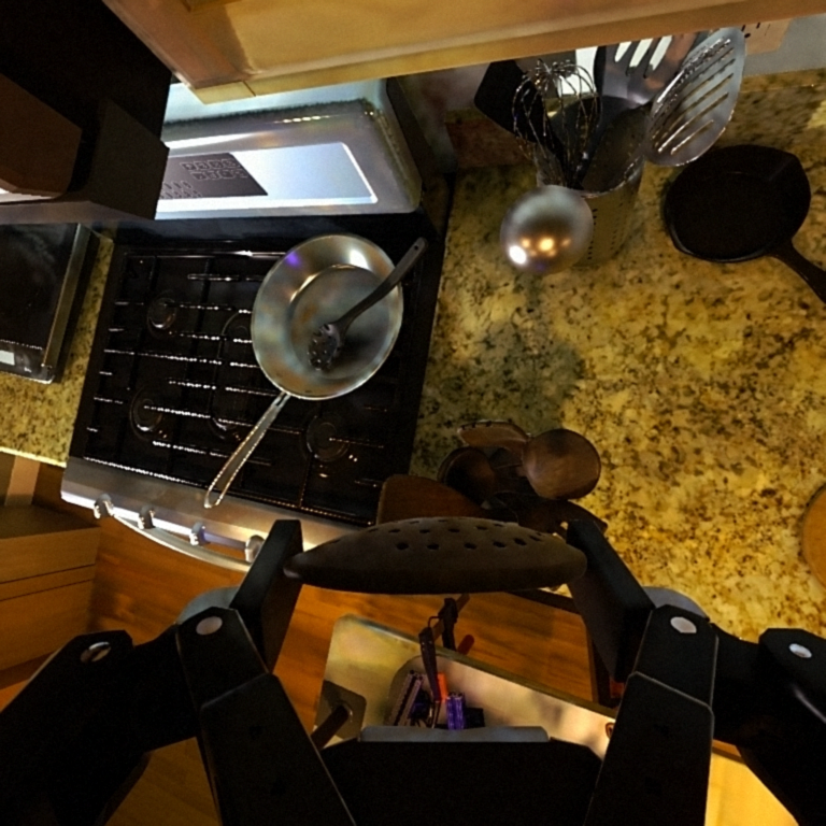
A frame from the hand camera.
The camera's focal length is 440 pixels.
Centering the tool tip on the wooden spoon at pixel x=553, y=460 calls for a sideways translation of thirteen centimetres right.
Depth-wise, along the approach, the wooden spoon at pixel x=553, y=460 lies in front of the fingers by twenty-seven centimetres.
